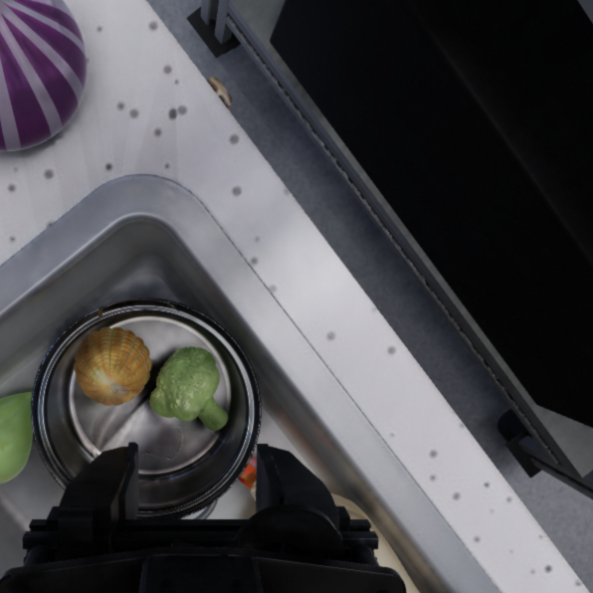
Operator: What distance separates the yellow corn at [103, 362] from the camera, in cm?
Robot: 21.6 cm or so.
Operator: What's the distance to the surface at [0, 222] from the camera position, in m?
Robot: I'd say 0.180 m.
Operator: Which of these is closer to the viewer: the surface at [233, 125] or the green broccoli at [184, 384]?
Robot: I'd say the surface at [233, 125].
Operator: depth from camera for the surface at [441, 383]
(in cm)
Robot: Roughly 82.2 cm from the viewpoint.
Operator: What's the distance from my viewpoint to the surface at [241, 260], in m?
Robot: About 0.196 m from the camera.
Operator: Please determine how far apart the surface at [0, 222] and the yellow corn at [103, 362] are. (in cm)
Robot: Roughly 7.0 cm.
